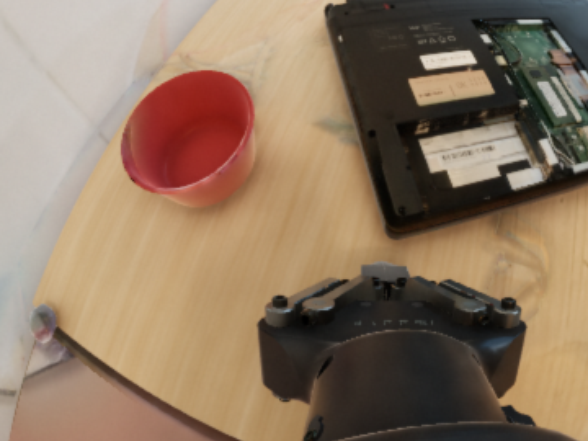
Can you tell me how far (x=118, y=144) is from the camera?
0.32 metres

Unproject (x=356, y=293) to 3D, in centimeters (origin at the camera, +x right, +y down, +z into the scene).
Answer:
(2.4, 2.9, 13.9)

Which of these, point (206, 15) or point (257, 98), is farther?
point (206, 15)

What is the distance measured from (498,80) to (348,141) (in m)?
0.14

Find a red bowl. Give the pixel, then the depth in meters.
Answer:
(203, 144), 0.293 meters

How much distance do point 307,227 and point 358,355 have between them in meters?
0.18

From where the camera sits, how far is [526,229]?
228 mm

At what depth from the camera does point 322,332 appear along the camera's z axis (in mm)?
113

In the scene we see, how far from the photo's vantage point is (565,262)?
21.3 centimetres

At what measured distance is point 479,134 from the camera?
25.1 centimetres

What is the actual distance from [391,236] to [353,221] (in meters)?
0.03

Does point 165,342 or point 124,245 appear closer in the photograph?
point 165,342

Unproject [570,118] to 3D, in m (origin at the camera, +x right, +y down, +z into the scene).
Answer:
(0.228, -0.081, 0.229)

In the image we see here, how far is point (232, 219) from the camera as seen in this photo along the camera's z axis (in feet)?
0.88

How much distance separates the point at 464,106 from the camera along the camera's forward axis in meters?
0.24

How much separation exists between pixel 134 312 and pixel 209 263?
73mm

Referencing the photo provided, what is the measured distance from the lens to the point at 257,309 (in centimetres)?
24.2

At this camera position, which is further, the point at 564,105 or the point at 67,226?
the point at 67,226
